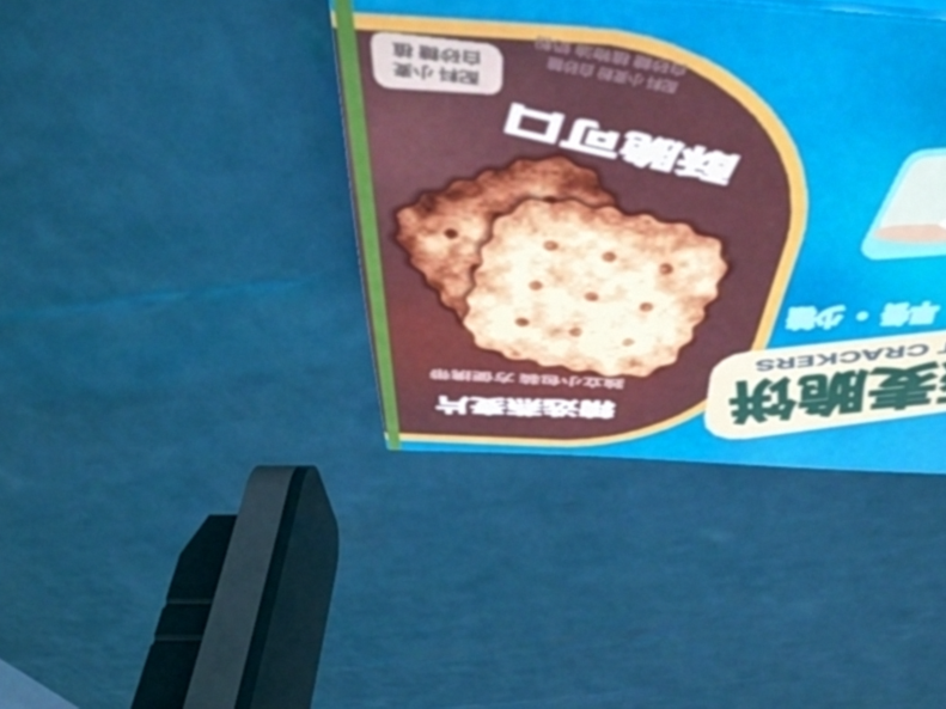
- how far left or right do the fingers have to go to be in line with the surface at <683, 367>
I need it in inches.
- From here, 0.6 inches to the right.
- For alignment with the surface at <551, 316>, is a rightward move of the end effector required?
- no
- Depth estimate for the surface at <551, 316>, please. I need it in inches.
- 8.1 inches.
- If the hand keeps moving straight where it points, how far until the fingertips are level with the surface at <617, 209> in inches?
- Around 2.7 inches forward.
